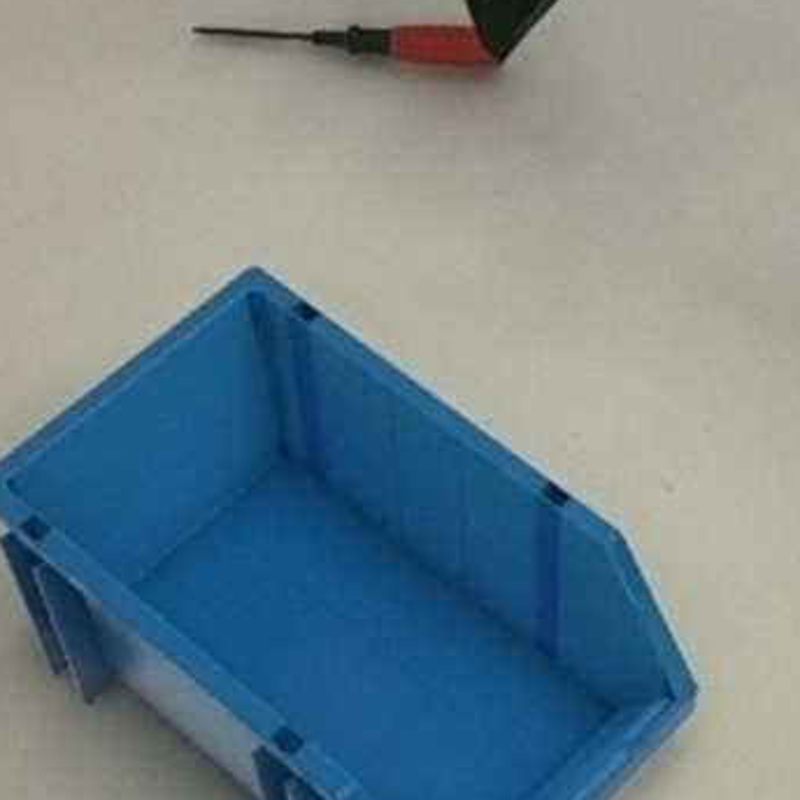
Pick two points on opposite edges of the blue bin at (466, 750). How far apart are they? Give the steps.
Real size ≈ 16.9 cm
Opposite edges: (201, 746), (481, 428)
Size in pixels = sqrt((481 - 201)^2 + (746 - 428)^2) = 424 px
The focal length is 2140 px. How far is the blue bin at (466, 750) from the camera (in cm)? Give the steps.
Depth = focal length * real size / size in pixels = 2140 * 16.9 / 424 = 85.3 cm
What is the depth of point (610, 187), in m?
1.06
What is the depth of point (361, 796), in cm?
74.5
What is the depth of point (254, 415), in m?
0.92
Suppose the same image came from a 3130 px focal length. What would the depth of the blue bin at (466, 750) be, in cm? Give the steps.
Depth = focal length * real size / size in pixels = 3130 * 16.9 / 424 = 124.8 cm
